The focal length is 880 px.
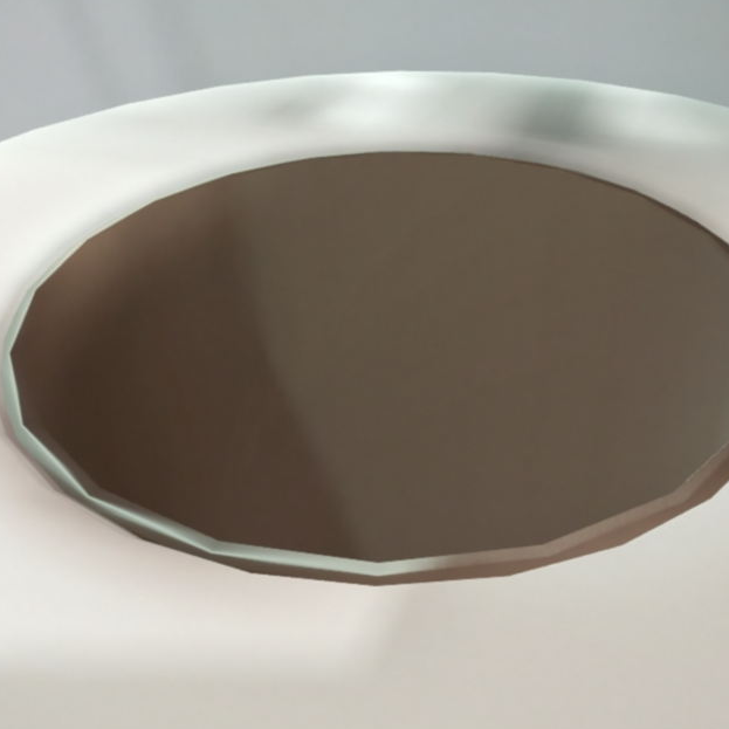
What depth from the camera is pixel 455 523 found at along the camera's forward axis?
0.076 meters

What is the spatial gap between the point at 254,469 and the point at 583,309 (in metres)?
0.028

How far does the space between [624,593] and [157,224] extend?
3.7 cm

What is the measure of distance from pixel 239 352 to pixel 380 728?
1.66 inches

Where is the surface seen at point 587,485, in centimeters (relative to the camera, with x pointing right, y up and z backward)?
(1.6, -0.9, -6.4)

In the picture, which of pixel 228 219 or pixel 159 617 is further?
pixel 228 219

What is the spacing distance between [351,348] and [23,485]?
0.038 m

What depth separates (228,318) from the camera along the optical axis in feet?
0.198

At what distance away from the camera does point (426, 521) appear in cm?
7.6

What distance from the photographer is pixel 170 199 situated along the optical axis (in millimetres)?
53

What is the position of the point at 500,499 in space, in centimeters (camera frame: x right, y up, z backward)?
(1.1, -1.1, -7.2)

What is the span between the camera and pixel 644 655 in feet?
0.078

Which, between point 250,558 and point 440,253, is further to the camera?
point 440,253

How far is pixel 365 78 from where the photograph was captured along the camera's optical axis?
6.9 centimetres

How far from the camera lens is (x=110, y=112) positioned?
64 millimetres

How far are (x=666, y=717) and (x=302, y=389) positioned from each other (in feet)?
0.154

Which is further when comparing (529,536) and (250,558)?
(529,536)

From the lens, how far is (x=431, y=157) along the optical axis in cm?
5.8

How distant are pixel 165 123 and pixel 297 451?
27 millimetres

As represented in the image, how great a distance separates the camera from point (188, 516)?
6.4 centimetres

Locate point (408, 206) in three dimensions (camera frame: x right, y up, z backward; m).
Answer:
(0.003, 0.011, -0.060)
